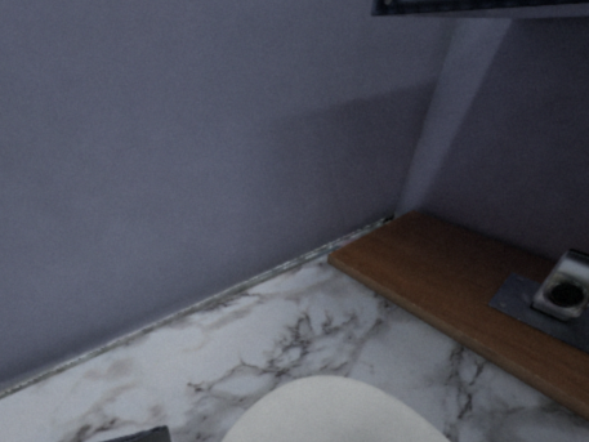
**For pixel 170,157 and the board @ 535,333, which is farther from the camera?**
board @ 535,333

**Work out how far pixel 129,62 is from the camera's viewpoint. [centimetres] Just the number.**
21.9

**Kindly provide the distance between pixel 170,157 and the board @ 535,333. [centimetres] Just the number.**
40.1

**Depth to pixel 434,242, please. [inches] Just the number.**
19.0

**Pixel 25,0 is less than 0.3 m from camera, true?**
yes

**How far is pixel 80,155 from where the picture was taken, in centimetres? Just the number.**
21.4

